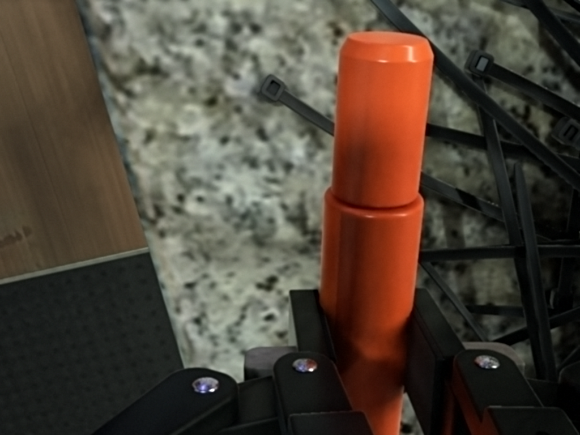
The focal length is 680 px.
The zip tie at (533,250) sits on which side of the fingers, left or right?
Confirmed: right.

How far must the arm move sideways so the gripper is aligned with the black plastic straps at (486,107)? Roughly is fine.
2in right or so.

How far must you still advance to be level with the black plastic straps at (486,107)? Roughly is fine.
Still 2in.

